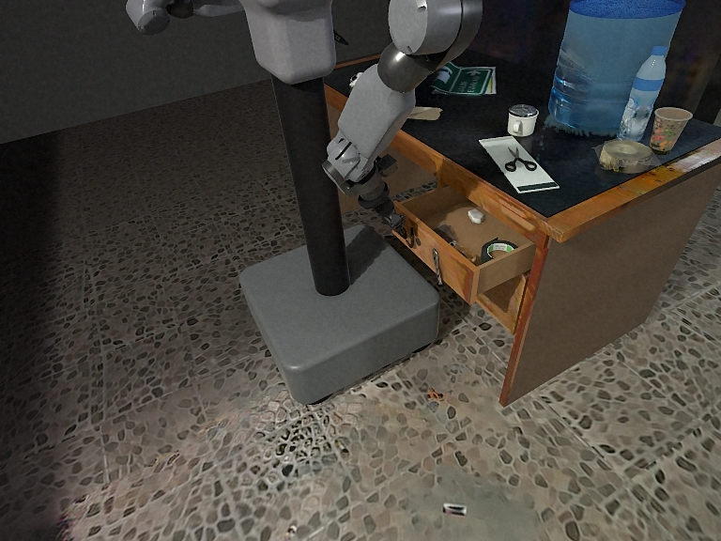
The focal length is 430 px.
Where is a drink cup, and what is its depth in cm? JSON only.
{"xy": [670, 117], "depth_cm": 104.1}
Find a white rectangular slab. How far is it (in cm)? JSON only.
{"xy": [542, 181], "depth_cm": 104.8}
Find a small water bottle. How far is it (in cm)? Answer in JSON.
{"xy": [651, 87], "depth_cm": 106.5}
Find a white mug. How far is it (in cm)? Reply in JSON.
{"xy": [521, 124], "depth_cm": 121.7}
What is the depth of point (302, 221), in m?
1.333
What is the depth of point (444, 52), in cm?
61.0
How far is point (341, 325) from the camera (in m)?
1.406
